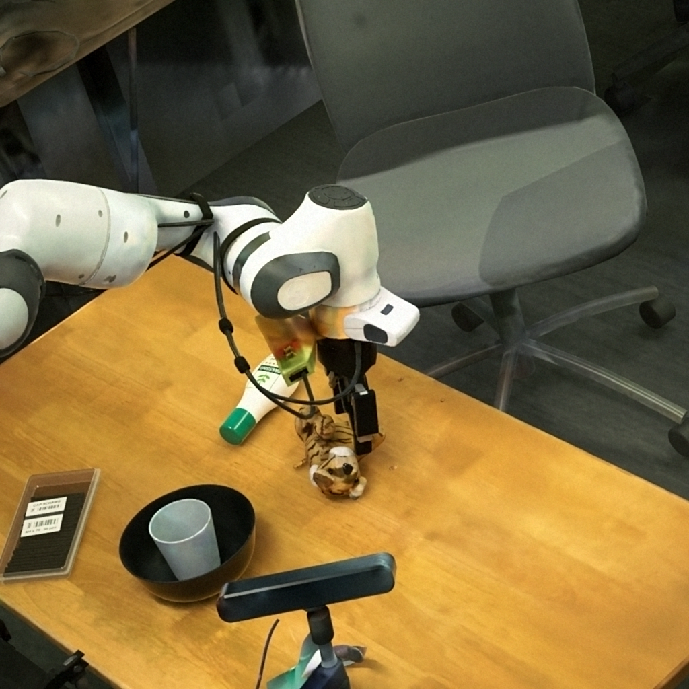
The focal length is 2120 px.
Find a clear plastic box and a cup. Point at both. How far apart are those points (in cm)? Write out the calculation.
Clear plastic box: pixel (51, 535), depth ≈ 268.2 cm
Cup: pixel (196, 542), depth ≈ 251.5 cm
Gap across the image ≈ 19.6 cm
Depth gap = 268.2 - 251.5 = 16.7 cm
Straight-line distance = √(gap across the image² + depth gap²) = √(19.6² + 16.7²) = 25.7 cm
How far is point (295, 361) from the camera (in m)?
2.499
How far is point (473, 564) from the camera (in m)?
2.481
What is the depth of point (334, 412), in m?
2.775
